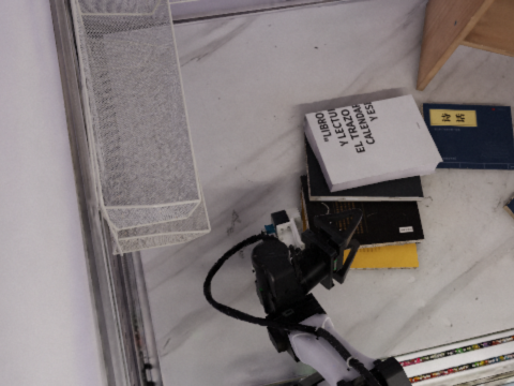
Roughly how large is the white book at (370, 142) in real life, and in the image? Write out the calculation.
True span ≈ 21.8 cm
Edges: (315, 153), (429, 132)
Span in pixels = √((429 − 315)² + (153 − 132)²) = 116 px
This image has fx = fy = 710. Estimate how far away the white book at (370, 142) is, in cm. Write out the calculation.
Depth = focal length × true span ÷ span in pixels = 710 × 21.8 ÷ 116 = 133.4 cm
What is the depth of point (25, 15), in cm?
62.8
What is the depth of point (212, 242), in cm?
127.2
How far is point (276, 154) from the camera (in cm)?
133.6
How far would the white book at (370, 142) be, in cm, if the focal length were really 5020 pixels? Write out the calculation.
Depth = focal length × true span ÷ span in pixels = 5020 × 21.8 ÷ 116 = 943.4 cm
